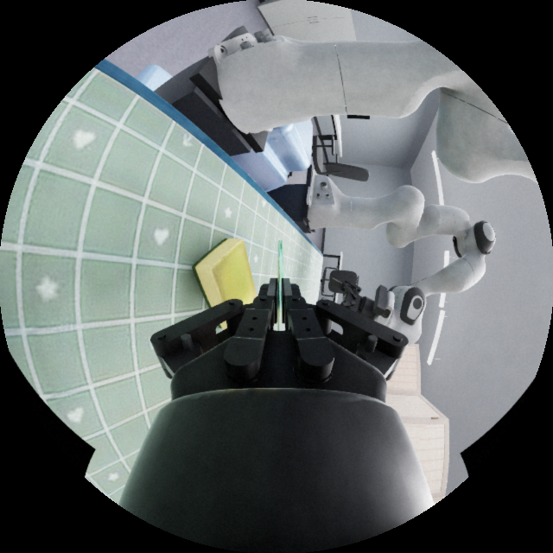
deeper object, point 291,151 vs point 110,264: point 291,151
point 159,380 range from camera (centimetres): 14.8
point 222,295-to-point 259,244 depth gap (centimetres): 12.9
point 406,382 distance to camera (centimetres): 110.7
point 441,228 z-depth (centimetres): 46.4
